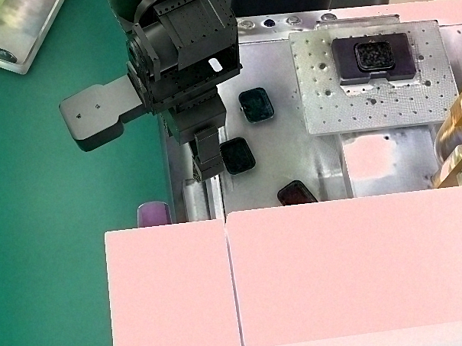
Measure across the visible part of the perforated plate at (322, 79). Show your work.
Real size ≈ 20.2 cm
Opposite edges: (298, 84), (451, 68)
Size in pixels = √((451 − 298)² + (84 − 68)²) = 154 px
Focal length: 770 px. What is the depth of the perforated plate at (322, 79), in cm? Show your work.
Distance = focal length × real size ÷ size in pixels = 770 × 20.2 ÷ 154 = 101.0 cm
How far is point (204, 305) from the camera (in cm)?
51.4
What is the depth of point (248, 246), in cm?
52.7
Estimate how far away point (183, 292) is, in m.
0.517
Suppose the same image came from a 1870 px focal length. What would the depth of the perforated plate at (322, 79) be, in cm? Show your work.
Distance = focal length × real size ÷ size in pixels = 1870 × 20.2 ÷ 154 = 245.3 cm
